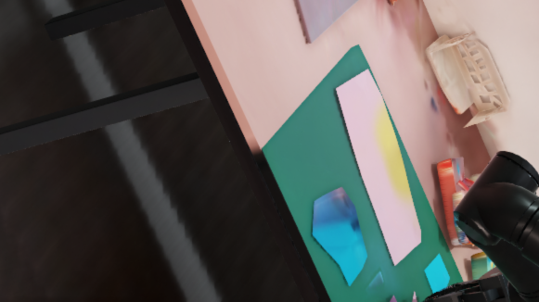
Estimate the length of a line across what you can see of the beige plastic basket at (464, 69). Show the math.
Physical span ≈ 15.3 cm
Opposite edges: (450, 38), (487, 119)
Span in pixels = √((487 − 450)² + (119 − 38)²) = 89 px
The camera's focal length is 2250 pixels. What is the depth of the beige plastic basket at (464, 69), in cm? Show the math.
Distance from the camera = focal length × physical span ÷ span in pixels = 2250 × 15.3 ÷ 89 = 386.8 cm
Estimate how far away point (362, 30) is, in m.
3.66
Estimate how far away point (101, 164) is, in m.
4.24
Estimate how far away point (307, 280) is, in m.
3.36
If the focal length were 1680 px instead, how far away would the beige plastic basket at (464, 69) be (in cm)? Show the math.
Distance from the camera = focal length × physical span ÷ span in pixels = 1680 × 15.3 ÷ 89 = 288.8 cm
